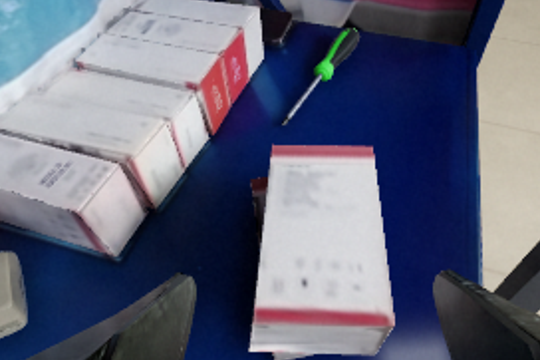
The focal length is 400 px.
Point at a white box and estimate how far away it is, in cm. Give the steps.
Location: (314, 217)
Endpoints: (321, 353), (326, 145)
Size in the image = √((326 - 321)² + (353 - 145)²) = 208 px
True size ≈ 12.8 cm
Distance = focal length · true size / size in the image = 400 · 12.8 / 208 = 24.6 cm
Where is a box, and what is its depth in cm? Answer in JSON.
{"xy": [72, 130], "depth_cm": 31.9}
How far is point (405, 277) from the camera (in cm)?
31.5
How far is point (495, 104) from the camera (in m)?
1.54
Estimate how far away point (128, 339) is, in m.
0.09
